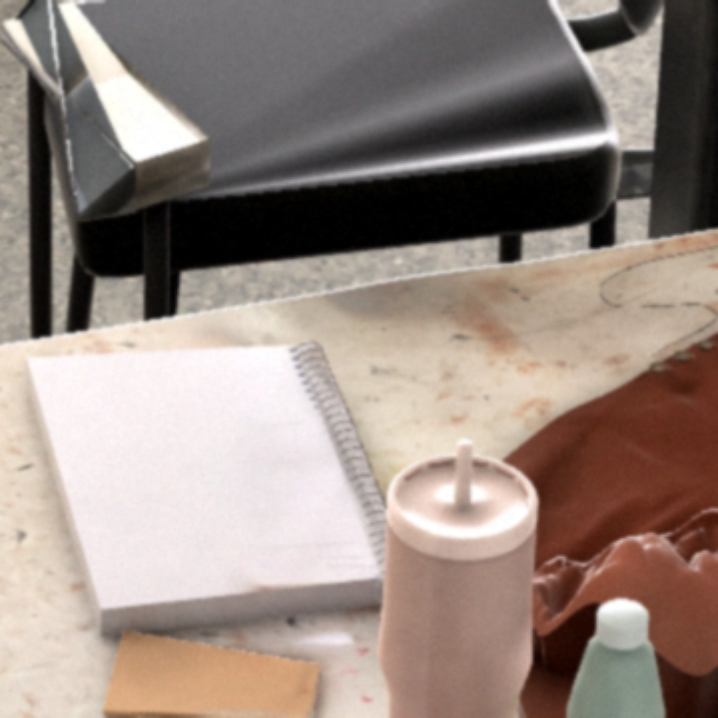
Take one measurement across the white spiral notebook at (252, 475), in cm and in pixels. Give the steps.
True size ≈ 21.4 cm
Edge pixels: (60, 497), (368, 462)
Apparent size = √((368 − 60)² + (497 − 462)²) = 310 px
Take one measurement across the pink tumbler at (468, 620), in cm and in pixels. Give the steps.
True size ≈ 9.2 cm
Edge pixels: (381, 618), (532, 623)
Apparent size = √((532 − 381)² + (623 − 618)²) = 151 px
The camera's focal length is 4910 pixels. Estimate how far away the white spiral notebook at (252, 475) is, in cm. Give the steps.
Depth = focal length × true size / apparent size = 4910 × 21.4 / 310 = 338.9 cm
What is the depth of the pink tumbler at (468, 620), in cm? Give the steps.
Depth = focal length × true size / apparent size = 4910 × 9.2 / 151 = 299.2 cm
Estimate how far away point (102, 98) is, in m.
4.357
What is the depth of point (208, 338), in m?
3.520
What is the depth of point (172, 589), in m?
3.236
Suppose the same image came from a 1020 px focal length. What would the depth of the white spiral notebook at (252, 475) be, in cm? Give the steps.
Depth = focal length × true size / apparent size = 1020 × 21.4 / 310 = 70.4 cm
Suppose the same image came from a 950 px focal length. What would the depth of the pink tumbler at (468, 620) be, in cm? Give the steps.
Depth = focal length × true size / apparent size = 950 × 9.2 / 151 = 57.9 cm
